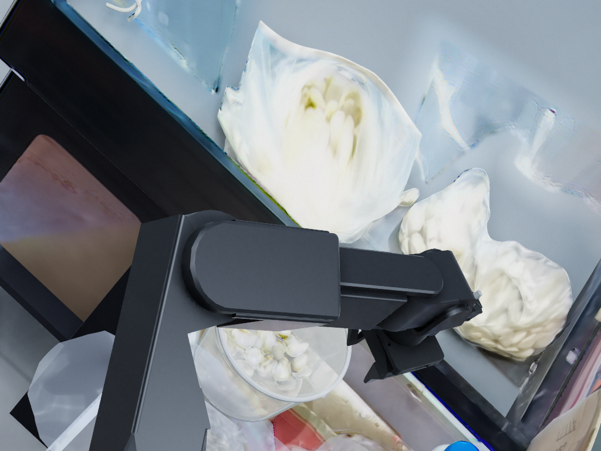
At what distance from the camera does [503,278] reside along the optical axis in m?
1.88

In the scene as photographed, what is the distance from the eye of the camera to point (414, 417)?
5.959 feet

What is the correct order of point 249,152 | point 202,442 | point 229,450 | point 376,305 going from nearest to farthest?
1. point 202,442
2. point 376,305
3. point 229,450
4. point 249,152

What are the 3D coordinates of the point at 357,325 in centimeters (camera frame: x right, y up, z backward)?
(5.6, -9.8, -146.7)

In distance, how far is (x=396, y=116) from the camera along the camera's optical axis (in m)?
1.88

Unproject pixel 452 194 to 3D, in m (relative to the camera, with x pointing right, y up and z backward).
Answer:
(0.195, 0.040, -1.918)

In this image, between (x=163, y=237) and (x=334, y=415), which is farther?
(x=334, y=415)

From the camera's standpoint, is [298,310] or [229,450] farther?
[229,450]

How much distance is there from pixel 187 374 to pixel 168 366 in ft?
0.07

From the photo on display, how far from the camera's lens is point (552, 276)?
6.270 ft

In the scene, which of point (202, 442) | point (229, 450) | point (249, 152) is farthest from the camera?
point (249, 152)

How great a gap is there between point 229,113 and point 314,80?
0.14 metres

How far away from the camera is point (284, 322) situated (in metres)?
1.35

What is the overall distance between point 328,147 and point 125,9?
301 millimetres

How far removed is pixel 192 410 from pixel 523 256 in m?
0.73

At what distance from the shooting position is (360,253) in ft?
4.69

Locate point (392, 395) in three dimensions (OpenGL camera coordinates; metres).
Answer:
(0.112, -0.206, -1.814)

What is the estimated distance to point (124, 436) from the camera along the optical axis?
1.24 m

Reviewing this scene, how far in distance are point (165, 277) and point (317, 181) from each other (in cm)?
53.6

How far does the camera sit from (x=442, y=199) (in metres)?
1.90

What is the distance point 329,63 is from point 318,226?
263 mm

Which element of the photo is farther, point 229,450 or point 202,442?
point 229,450

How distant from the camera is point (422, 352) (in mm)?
1592
